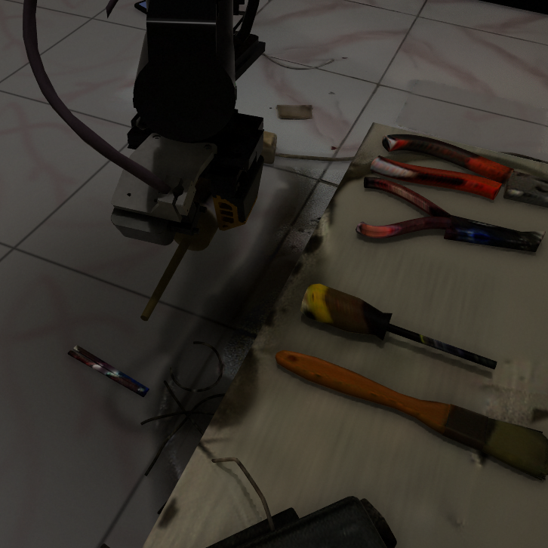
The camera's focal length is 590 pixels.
is the yellow handled screwdriver at pixel 316,304 more distant from the lens than the orange handled pliers at pixel 539,189
Write 1 for yes and 0 for no.
Answer: 0
Tell me the distance from the viewpoint to the red handled pliers at pixel 518,239. I need it in m.
Answer: 0.524
Nearer to camera: the orange handled paint brush at pixel 486,438, or pixel 27,21?
Answer: pixel 27,21
